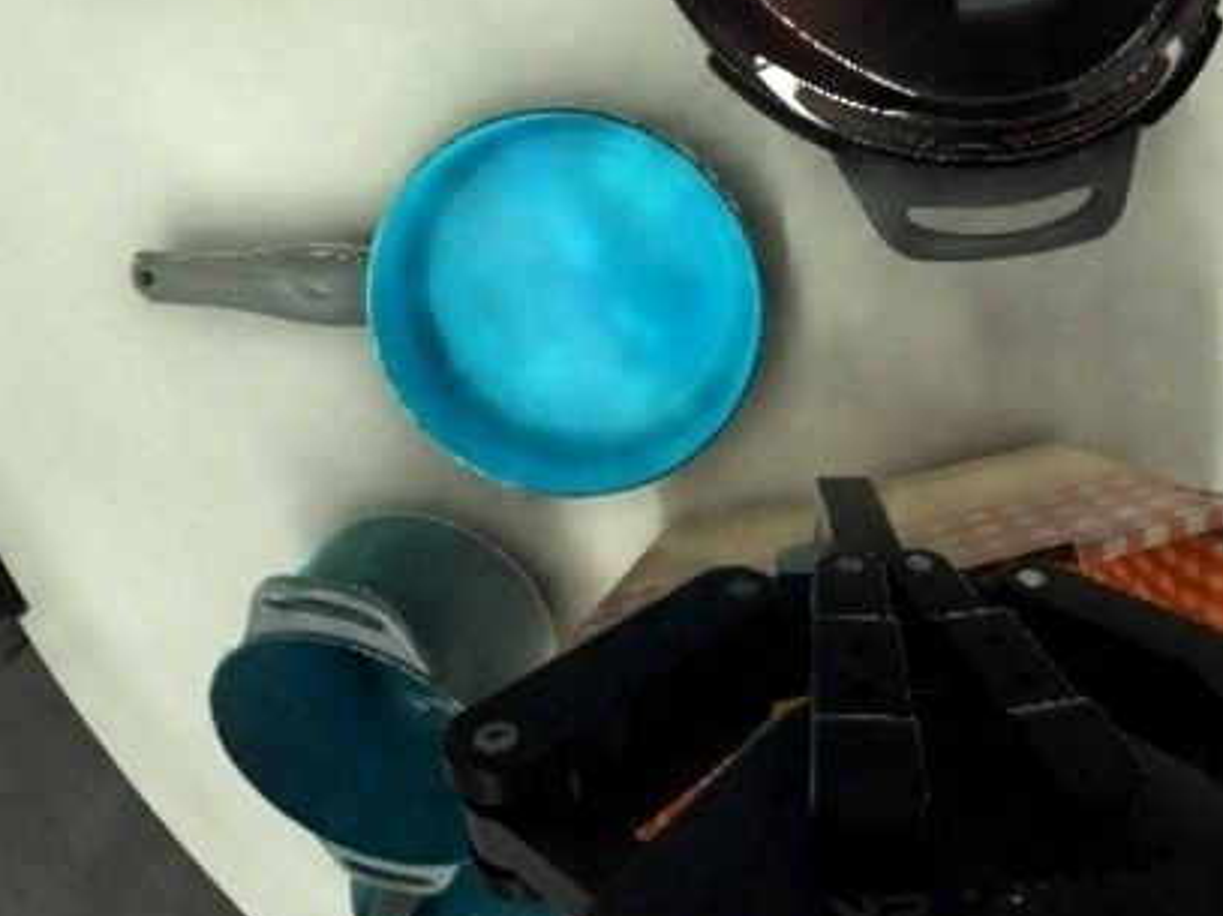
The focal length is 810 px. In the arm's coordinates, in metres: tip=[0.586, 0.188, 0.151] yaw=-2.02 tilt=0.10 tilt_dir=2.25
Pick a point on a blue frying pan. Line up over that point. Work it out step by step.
Blue frying pan: pixel (542, 334)
Where the gripper would land: (811, 378)
Error right in the picture: about -0.085 m
Error up in the picture: about 0.016 m
Picture right, in the arm's axes = (cos(yaw), sin(yaw)) = (cos(-2.02), sin(-2.02)) = (-0.434, -0.901)
Picture up, in the arm's axes = (-sin(yaw), cos(yaw)) = (0.901, -0.434)
Move = error right * picture right + error up * picture up = -0.085 * (-0.434, -0.901) + 0.016 * (0.901, -0.434) = (0.051, 0.070) m
Goal = tip + move = (0.586, 0.188) + (0.051, 0.070) = (0.637, 0.258) m
Length of the move = sqrt(0.051^2 + 0.070^2) = 0.087 m
Already lined up (within 0.02 m)? 0.087 >= 0.02, so no
